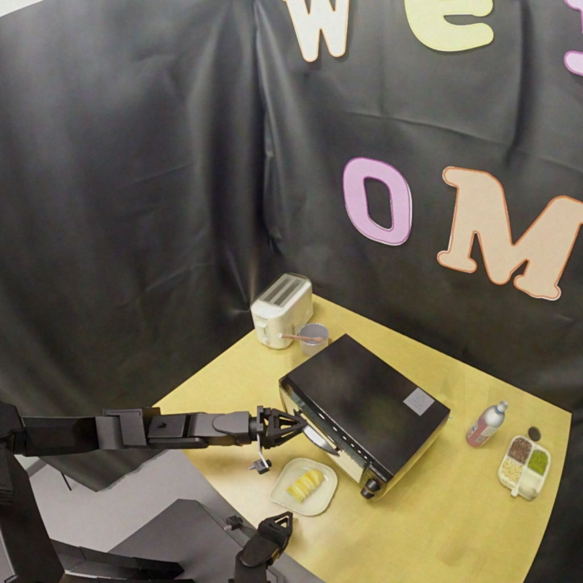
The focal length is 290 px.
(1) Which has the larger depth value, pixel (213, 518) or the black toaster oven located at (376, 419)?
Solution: pixel (213, 518)
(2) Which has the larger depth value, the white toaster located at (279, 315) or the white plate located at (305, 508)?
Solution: the white toaster
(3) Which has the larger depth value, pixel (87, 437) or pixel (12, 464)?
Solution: pixel (87, 437)
